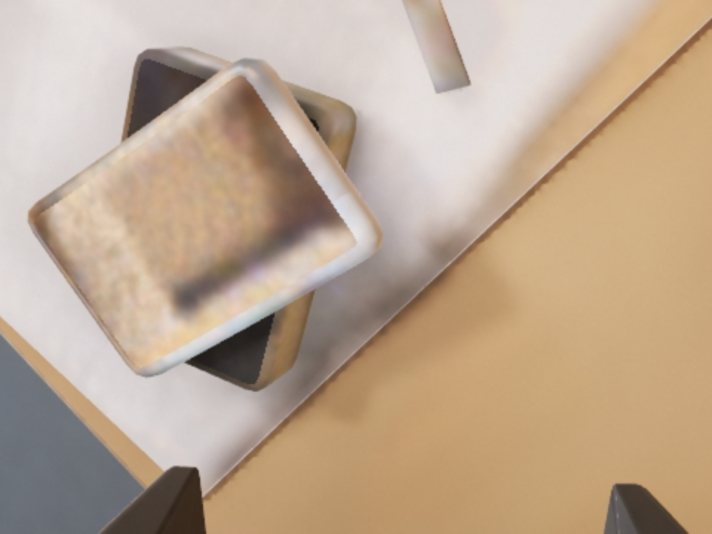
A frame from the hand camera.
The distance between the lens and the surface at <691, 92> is 23.5 cm.
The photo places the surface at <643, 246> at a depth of 24.7 cm.
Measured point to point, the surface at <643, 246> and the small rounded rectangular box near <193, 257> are 11.1 cm apart.
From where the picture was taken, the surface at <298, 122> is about 24.1 cm away.
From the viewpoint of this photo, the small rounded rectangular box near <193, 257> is 25.9 cm away.
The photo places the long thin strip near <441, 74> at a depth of 25.3 cm.
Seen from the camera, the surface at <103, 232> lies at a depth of 26.8 cm.
